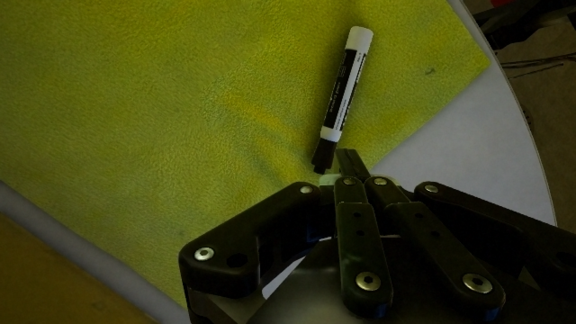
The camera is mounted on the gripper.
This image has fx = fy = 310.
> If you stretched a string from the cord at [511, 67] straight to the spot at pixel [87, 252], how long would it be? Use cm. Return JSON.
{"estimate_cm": 53.4}
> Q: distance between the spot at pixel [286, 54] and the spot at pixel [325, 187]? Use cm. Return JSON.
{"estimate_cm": 16.0}
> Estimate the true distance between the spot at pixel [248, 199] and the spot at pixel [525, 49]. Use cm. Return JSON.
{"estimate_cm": 116.6}
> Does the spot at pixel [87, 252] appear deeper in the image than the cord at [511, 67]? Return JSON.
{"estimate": false}
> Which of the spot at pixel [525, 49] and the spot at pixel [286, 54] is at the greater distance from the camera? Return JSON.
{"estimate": "spot at pixel [525, 49]"}
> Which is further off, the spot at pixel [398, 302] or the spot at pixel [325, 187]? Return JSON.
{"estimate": "spot at pixel [325, 187]"}
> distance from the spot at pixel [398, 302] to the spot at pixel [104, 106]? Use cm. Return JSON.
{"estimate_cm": 25.9}
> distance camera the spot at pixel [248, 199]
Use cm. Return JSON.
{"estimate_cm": 28.0}
